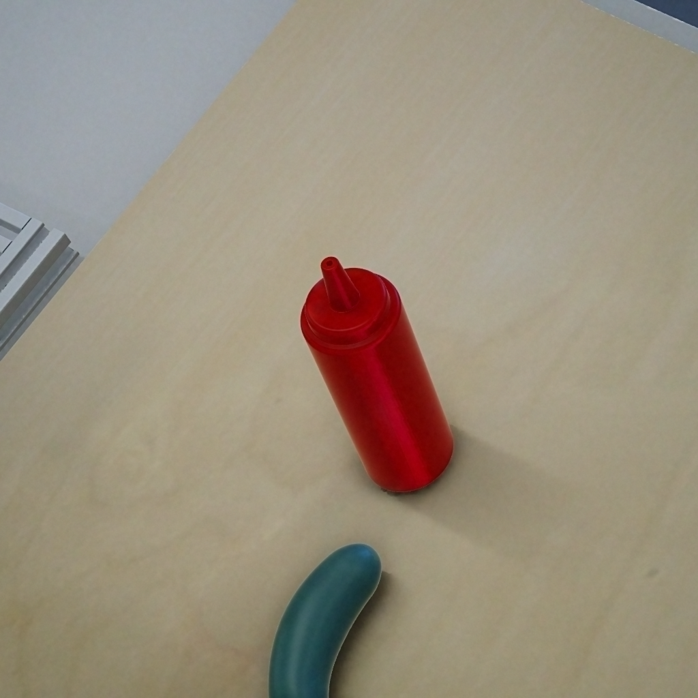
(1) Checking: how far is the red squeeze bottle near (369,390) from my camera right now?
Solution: Approximately 0.645m.
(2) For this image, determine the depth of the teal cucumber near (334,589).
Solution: Roughly 0.656m from the viewpoint.
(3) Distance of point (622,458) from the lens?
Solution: It's roughly 0.678m from the lens.
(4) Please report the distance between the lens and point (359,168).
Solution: Around 0.785m.
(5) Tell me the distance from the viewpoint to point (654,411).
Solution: The camera is 0.685m from point (654,411).
